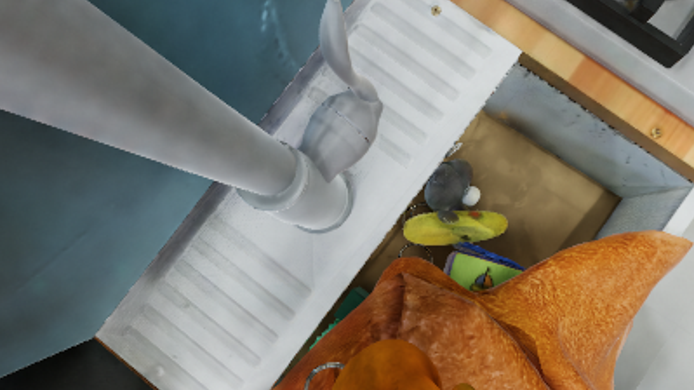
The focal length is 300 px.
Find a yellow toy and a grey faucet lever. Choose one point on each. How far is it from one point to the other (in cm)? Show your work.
Yellow toy: pixel (425, 232), depth: about 24.5 cm
Grey faucet lever: pixel (355, 119), depth: about 14.3 cm
Offset in the image plane: about 7.2 cm
Depth offset = 24.5 - 14.3 = 10.2 cm
Total distance = sqrt(offset in the image plane^2 + depth offset^2) = sqrt(7.2^2 + 10.2^2) = 12.5 cm
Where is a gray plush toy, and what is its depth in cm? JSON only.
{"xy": [453, 178], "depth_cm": 24.6}
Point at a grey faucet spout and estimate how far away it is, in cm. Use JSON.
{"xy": [105, 79], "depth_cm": 4.6}
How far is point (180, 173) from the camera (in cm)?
12.6
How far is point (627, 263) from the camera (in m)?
0.194
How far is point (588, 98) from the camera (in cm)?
20.3
